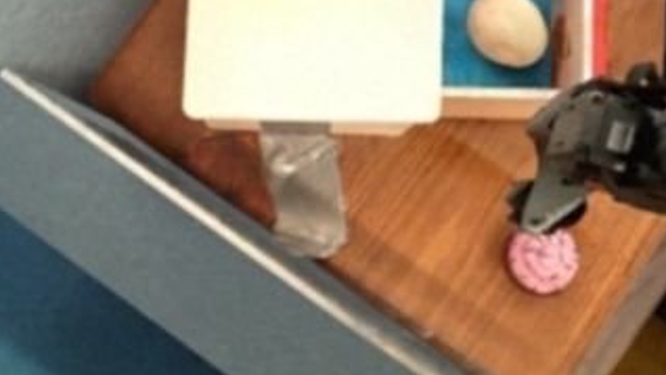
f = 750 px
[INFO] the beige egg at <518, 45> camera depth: 18.8 in.
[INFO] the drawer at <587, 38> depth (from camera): 18.3 in.
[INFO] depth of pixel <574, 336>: 21.4 in.
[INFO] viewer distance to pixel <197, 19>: 17.5 in.
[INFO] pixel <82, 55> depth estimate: 20.2 in.
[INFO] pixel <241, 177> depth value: 21.4 in.
